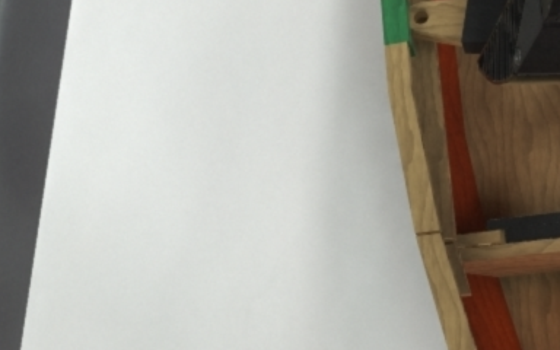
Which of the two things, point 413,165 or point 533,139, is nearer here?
point 413,165

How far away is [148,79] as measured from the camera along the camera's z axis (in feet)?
1.648

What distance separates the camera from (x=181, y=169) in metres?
0.479

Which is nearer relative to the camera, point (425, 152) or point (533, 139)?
point (425, 152)

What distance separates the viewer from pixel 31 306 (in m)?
0.486

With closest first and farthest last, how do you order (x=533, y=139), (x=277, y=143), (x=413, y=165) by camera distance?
(x=413, y=165)
(x=533, y=139)
(x=277, y=143)

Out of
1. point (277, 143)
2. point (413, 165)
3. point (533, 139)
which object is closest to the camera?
point (413, 165)

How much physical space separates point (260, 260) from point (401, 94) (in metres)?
0.158

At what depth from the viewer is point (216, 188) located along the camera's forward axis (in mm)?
468

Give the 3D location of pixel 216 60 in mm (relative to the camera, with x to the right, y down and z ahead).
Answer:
(-36, -64, 491)

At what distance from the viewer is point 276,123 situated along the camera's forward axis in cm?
46.7

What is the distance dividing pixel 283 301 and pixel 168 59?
0.519 ft

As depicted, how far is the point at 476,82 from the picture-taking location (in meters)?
0.368

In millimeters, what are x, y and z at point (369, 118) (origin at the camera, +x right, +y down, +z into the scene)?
(46, -29, 450)

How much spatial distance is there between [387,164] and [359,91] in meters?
0.043

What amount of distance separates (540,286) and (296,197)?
0.500 feet

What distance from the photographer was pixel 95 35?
524 mm

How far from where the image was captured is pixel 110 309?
0.470 m

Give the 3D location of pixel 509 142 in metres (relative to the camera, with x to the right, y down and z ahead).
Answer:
(0.092, -0.013, 0.355)

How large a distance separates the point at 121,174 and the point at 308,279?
0.416 ft

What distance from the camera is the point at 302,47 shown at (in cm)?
47.5

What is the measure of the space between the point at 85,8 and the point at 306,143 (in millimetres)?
175

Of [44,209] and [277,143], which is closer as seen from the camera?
[277,143]
